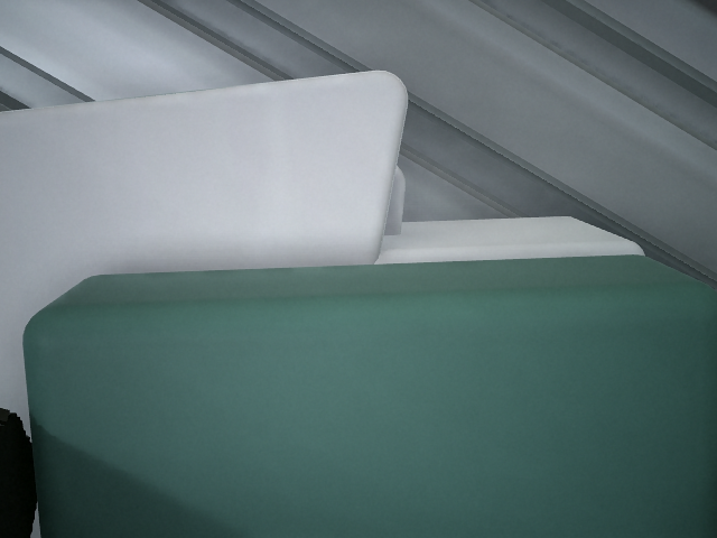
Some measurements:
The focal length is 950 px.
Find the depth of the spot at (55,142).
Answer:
0.131 m
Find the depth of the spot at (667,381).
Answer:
0.107 m
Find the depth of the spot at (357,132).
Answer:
0.131 m
